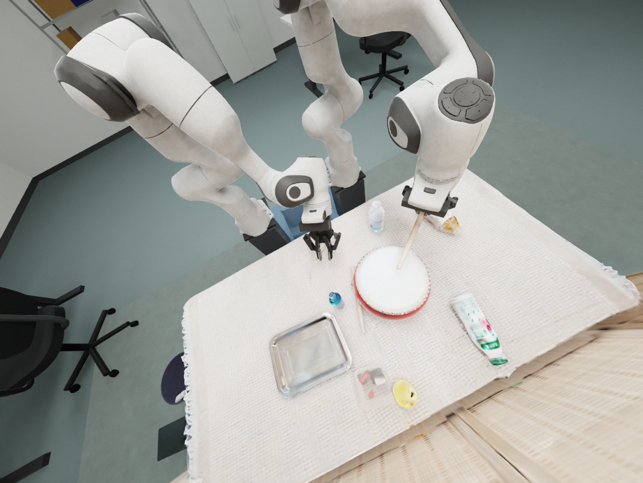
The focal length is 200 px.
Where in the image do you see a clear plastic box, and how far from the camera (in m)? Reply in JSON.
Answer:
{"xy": [368, 385], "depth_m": 0.503}

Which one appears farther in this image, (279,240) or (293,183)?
(279,240)

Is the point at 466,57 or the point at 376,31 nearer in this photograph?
the point at 466,57

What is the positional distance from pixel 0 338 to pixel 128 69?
6.055 ft

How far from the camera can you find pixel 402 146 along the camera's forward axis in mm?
381

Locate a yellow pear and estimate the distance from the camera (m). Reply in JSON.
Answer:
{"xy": [401, 386], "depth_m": 0.521}

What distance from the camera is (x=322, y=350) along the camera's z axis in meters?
0.668

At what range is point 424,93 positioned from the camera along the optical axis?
313 mm

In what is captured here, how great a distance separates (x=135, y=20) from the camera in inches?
14.48

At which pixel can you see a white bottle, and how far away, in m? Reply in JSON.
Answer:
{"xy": [475, 324], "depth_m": 0.555}

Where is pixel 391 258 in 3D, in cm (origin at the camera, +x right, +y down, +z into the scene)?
(22.3, 5.4, 62.5)

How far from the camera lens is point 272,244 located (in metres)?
1.056

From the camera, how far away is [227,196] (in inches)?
30.00

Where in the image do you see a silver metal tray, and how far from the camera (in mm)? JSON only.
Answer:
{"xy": [297, 369], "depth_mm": 659}

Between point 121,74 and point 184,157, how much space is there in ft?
0.785

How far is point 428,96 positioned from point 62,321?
2319 millimetres

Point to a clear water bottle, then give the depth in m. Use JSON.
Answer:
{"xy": [373, 214], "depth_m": 0.711}

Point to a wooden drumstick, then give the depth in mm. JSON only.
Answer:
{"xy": [411, 236], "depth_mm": 561}

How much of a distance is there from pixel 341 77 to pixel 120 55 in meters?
0.522

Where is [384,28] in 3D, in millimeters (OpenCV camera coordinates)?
(116, -394, 364)

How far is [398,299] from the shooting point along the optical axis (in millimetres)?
565

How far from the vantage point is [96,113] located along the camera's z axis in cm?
37.1

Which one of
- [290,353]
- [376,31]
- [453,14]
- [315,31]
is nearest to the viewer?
[453,14]
